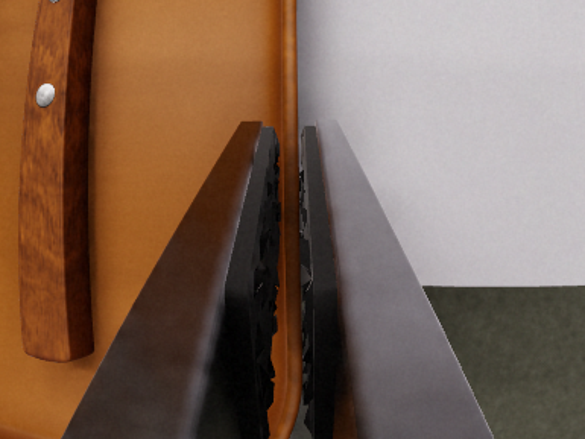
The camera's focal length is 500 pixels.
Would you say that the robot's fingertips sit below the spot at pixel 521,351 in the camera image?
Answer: no
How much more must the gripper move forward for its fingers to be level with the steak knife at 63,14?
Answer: 29 mm
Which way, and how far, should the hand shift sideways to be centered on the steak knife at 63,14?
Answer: 55 mm to the left
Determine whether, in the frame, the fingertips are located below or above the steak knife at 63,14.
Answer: below
